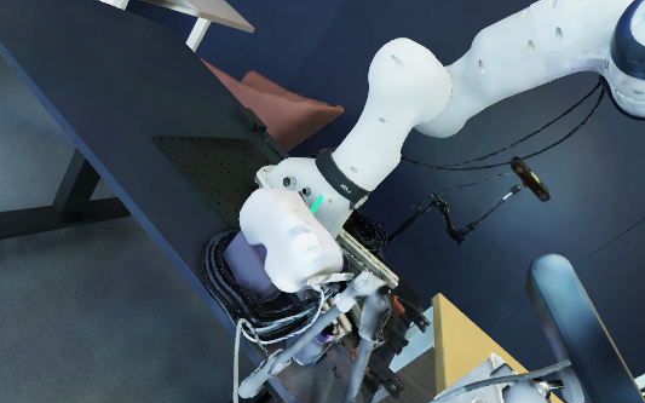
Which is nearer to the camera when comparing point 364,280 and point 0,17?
point 364,280

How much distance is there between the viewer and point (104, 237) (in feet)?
4.579

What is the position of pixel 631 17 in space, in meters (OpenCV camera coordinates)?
(0.336, -0.197, 0.381)

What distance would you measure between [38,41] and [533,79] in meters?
0.882

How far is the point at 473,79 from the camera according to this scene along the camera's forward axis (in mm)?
567

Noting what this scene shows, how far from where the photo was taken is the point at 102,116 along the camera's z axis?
0.694 meters

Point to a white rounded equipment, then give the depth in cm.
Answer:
[266, 240], 55.0 cm

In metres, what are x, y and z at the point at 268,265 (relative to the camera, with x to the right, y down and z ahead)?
(-0.081, 0.102, 0.547)

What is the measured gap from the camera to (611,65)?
17.09 inches

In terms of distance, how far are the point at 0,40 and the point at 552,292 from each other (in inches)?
35.39

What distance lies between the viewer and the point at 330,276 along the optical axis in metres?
0.561

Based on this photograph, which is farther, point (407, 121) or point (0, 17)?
point (0, 17)

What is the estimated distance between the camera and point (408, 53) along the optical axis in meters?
0.542

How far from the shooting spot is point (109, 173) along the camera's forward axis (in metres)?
0.599

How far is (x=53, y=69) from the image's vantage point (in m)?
0.708

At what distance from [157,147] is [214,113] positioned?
31.4 centimetres

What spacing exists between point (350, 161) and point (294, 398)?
0.409 meters

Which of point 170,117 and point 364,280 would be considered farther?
point 170,117
